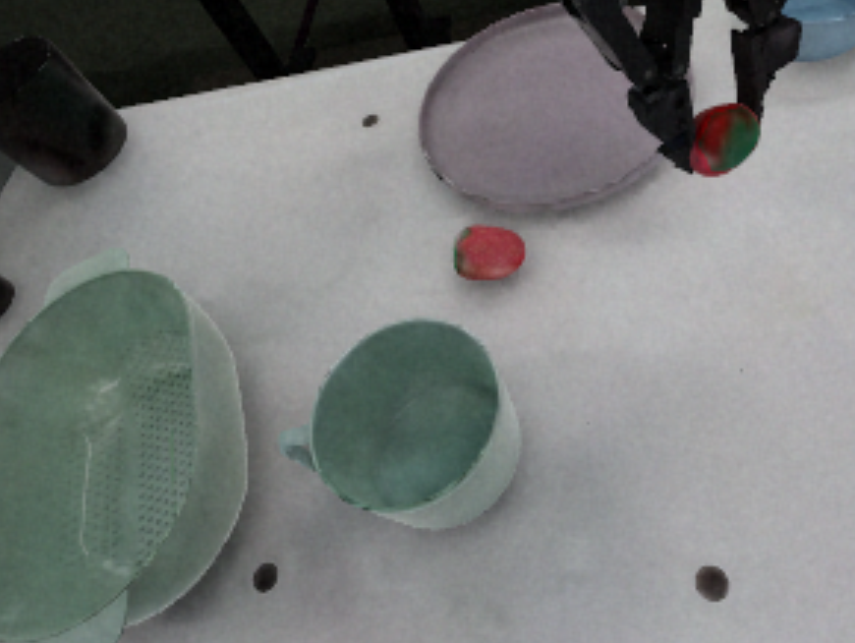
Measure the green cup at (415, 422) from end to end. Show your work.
Physical size ≈ 14.0 cm
Opposite edges: (336, 361), (504, 491)
Apparent size = √((504 − 336)² + (491 − 361)²) = 212 px
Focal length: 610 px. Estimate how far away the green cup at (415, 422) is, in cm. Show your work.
Distance = focal length × physical size ÷ apparent size = 610 × 14.0 ÷ 212 = 40.3 cm
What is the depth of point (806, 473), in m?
0.378
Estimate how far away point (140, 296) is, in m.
0.510
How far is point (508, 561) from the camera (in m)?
0.395
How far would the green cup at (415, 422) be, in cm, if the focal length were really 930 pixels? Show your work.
Distance = focal length × physical size ÷ apparent size = 930 × 14.0 ÷ 212 = 61.4 cm
